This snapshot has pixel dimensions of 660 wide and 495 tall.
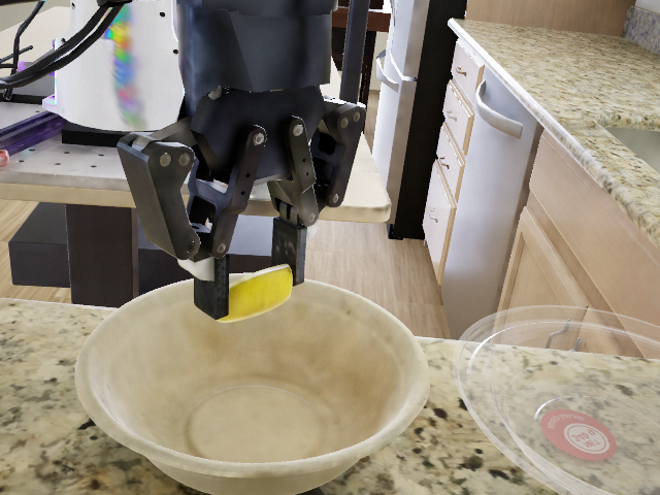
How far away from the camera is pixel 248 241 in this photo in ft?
4.398

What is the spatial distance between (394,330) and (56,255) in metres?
0.963

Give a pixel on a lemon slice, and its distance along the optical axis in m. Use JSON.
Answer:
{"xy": [274, 287], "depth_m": 0.383}

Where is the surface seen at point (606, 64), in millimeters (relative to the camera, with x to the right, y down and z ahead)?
(762, -504, 1910)

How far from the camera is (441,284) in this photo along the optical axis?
2311mm

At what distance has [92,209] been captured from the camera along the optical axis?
0.858 metres

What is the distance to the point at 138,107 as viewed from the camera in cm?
78.1

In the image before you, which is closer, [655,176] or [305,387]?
[305,387]

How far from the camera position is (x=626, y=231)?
3.267 feet

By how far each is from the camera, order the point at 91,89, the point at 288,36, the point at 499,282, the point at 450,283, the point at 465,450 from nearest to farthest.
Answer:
the point at 288,36 < the point at 465,450 < the point at 91,89 < the point at 499,282 < the point at 450,283

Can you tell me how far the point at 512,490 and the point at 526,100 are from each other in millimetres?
1158

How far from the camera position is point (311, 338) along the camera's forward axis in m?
0.499

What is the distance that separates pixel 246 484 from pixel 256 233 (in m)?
1.040

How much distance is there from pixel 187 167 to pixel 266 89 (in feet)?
0.162

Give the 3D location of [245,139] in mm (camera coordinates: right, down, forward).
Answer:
(-39, -50, 325)

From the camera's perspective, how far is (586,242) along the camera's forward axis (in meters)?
1.135

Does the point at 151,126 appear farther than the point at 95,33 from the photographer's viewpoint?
Yes

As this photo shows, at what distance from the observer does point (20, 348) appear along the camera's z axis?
1.634 ft
